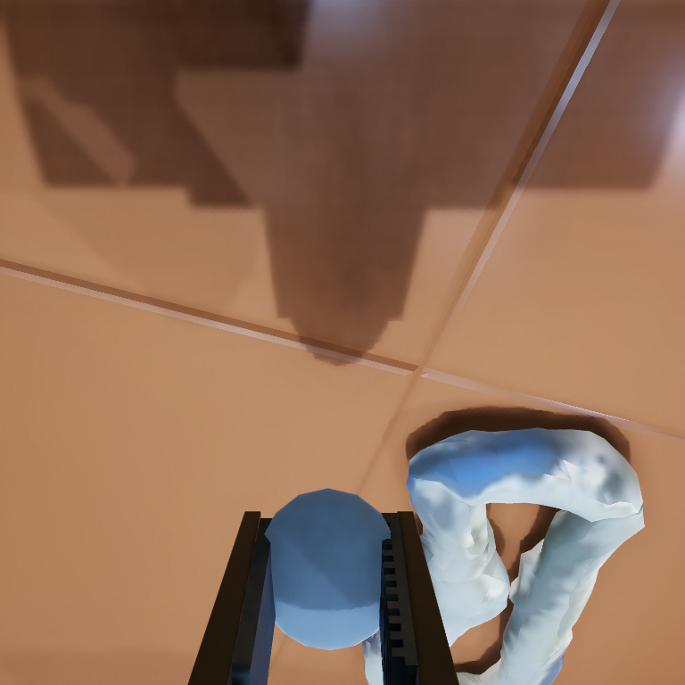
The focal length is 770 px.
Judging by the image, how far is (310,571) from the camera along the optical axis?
15.4 cm

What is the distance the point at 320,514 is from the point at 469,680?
0.233 metres

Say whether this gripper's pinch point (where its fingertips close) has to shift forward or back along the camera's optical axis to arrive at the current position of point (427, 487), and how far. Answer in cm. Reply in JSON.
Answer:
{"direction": "forward", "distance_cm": 7.9}

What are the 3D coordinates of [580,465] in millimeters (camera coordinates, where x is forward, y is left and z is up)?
(241, -75, -39)

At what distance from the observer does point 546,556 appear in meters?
0.272

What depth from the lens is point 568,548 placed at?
26.1 cm

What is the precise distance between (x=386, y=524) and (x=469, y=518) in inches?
4.02

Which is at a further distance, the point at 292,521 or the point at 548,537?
the point at 548,537

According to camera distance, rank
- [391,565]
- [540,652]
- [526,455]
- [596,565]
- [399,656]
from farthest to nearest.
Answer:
[540,652], [596,565], [526,455], [391,565], [399,656]

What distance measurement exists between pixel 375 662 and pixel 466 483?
0.374ft

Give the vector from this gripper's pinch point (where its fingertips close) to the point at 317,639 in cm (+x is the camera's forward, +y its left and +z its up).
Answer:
(0.2, 0.3, -1.8)

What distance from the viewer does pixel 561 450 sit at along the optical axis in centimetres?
24.3

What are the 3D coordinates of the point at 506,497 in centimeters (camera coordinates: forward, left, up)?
(24.5, -5.2, -4.9)

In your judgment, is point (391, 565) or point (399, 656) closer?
point (399, 656)

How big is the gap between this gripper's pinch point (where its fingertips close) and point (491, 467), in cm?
8.6

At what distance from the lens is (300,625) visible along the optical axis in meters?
0.166

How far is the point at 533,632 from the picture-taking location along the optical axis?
0.294m

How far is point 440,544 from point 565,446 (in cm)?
5.6

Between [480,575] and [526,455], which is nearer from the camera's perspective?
[526,455]

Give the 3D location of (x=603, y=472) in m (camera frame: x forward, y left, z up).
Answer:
(0.240, -0.082, -0.041)

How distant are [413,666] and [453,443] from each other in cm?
12.7

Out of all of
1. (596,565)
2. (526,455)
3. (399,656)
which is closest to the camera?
(399,656)

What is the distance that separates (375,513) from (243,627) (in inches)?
1.42

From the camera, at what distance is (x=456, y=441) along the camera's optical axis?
246mm

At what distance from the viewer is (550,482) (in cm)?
24.1

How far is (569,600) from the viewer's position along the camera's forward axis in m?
0.276
